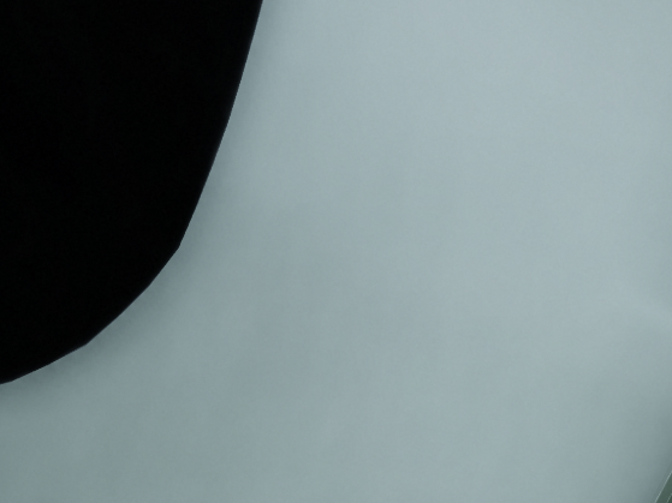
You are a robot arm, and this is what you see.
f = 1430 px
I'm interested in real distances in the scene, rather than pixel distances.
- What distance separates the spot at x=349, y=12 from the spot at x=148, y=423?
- The actual distance between the spot at x=349, y=12 and the spot at x=148, y=423 is close to 59 mm.
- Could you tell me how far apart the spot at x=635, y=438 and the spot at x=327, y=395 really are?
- The estimated distance from the spot at x=327, y=395 to the spot at x=635, y=438 is 59 mm.
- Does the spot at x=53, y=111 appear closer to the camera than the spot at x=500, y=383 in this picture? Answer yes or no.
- Yes.
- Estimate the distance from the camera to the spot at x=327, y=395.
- The photo places the spot at x=327, y=395 at a depth of 200 mm.
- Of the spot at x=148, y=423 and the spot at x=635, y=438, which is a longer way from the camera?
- Of the spot at x=148, y=423 and the spot at x=635, y=438, the camera is farther from the spot at x=635, y=438.
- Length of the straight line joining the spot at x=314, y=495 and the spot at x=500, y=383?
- Between the spot at x=314, y=495 and the spot at x=500, y=383, the distance is 33 mm.
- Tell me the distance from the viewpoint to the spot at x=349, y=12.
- The distance from the camera to the spot at x=349, y=12 is 182 mm.
